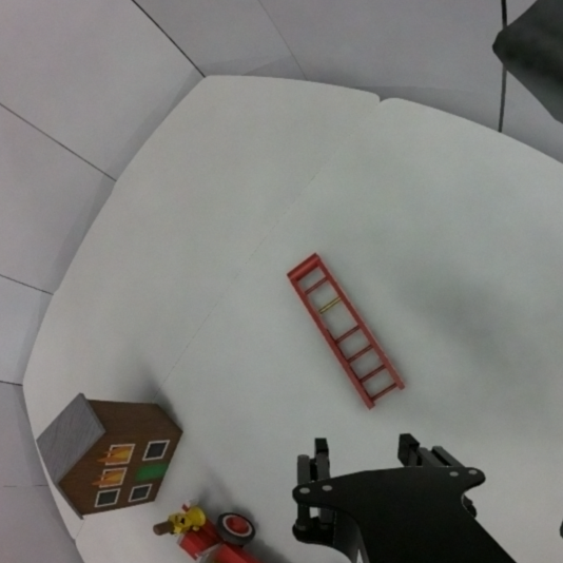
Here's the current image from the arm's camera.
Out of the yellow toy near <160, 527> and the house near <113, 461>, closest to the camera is the yellow toy.
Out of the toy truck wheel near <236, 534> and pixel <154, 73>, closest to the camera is the toy truck wheel near <236, 534>.
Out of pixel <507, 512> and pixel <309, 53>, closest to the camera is pixel <507, 512>.
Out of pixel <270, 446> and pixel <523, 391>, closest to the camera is pixel <523, 391>.
